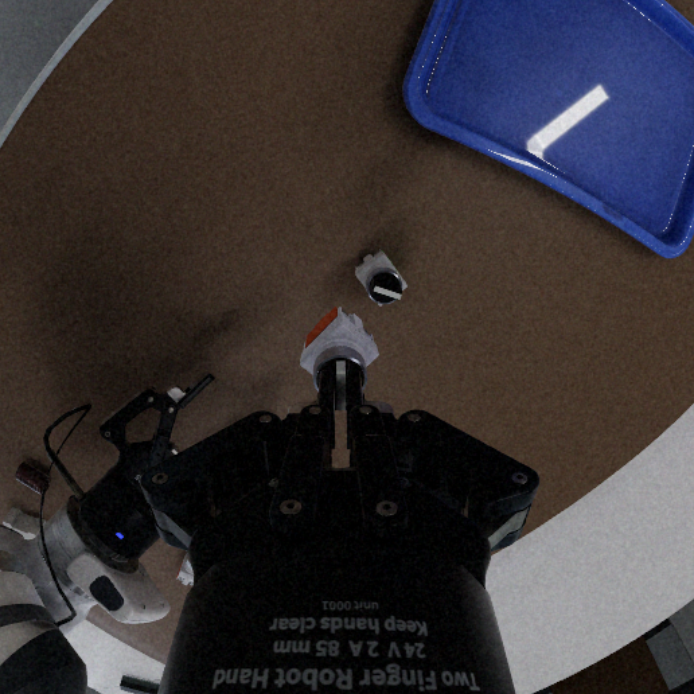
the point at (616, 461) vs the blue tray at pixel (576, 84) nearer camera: The blue tray at pixel (576, 84).
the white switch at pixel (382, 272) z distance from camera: 0.308 metres.
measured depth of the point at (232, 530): 0.104 metres.
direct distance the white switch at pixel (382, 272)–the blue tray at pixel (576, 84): 0.265 metres.
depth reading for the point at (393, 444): 0.153 metres.
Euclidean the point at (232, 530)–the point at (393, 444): 0.070 metres.
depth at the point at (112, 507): 0.282 metres.
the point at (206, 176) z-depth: 0.330 metres.
